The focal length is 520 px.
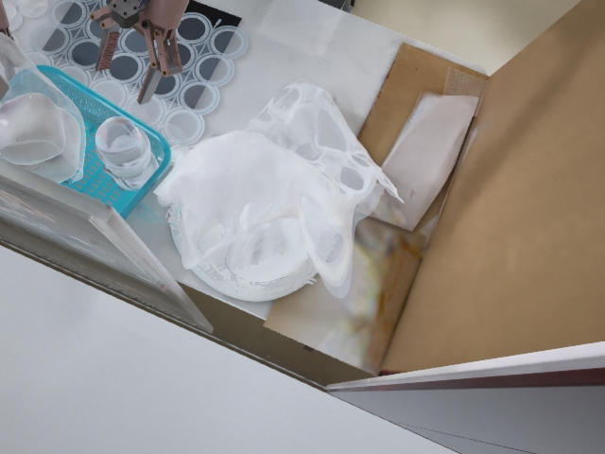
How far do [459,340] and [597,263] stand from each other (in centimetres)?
20.3

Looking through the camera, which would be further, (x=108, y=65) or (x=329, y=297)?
(x=329, y=297)

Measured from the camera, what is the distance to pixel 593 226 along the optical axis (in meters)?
0.500

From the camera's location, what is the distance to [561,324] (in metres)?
0.475

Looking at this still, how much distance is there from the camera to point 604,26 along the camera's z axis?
0.668 metres

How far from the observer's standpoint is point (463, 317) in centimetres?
64.5

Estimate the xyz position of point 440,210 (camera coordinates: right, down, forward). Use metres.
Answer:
(0.236, -0.028, 0.891)

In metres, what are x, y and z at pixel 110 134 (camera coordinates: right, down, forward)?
(-0.287, -0.138, 0.781)

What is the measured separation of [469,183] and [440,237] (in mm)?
98

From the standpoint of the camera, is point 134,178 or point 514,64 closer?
point 134,178

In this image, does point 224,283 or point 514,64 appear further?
point 514,64

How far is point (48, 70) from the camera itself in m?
0.857

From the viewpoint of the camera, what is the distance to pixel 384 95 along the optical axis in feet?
3.154

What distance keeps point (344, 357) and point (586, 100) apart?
1.583ft

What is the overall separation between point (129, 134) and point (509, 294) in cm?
57.7

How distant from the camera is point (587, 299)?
0.461 metres

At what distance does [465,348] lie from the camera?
0.607 m
